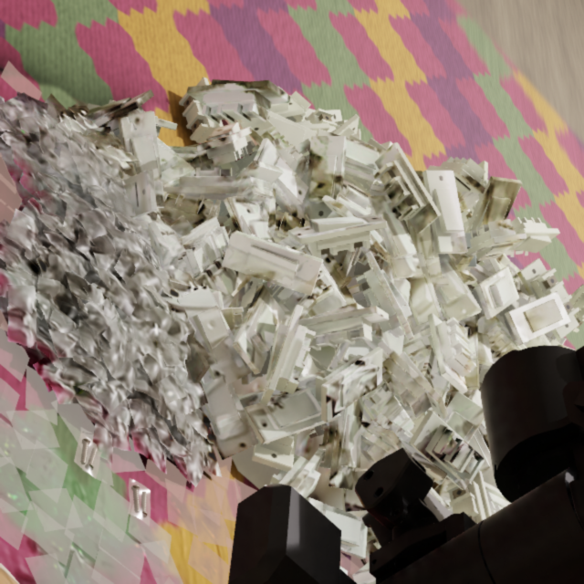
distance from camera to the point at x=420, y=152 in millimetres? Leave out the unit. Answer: 1425
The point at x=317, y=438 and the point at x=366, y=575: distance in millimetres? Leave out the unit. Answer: 85
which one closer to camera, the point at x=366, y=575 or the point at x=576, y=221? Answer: point at x=366, y=575
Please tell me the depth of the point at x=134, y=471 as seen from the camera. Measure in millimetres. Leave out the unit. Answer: 803
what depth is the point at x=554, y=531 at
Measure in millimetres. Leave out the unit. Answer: 634
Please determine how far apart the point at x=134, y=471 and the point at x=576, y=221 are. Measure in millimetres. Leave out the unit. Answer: 996
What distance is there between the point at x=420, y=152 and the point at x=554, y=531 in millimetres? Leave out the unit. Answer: 822
